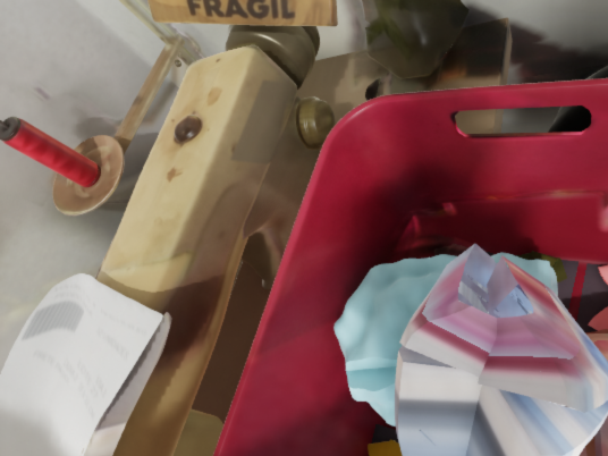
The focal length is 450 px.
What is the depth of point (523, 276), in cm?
22.3
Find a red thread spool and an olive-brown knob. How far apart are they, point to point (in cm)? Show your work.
Red thread spool: pixel (17, 138), depth ≈ 50.9 cm
Olive-brown knob: pixel (309, 117), depth ≈ 42.5 cm
Gap in the image plane ≈ 34.1 cm
Depth gap = 50.9 - 42.5 = 8.4 cm
Straight-line distance = √(gap in the image plane² + depth gap²) = √(34.1² + 8.4²) = 35.1 cm
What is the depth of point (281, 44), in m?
0.429
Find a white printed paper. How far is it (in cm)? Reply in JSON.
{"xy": [90, 404], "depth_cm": 27.5}
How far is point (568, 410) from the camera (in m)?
0.212
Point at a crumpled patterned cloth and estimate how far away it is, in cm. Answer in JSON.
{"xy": [498, 411], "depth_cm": 21.5}
